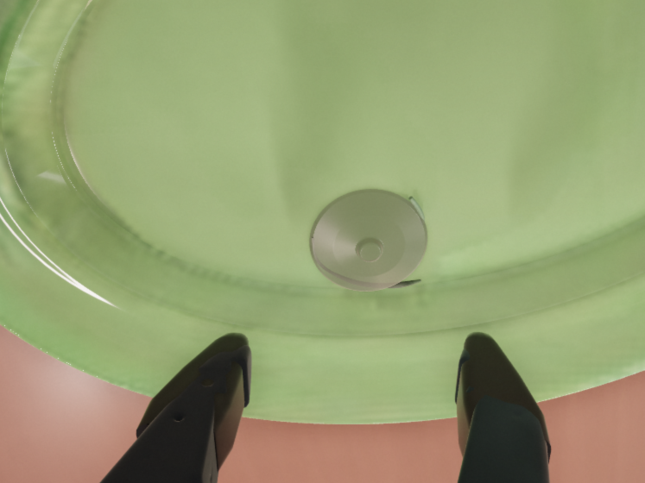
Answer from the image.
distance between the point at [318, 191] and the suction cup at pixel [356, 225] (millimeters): 12
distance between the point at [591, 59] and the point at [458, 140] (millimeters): 31
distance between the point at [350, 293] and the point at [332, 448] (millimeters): 57
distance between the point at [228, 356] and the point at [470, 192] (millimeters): 68
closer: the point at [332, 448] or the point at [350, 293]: point at [350, 293]
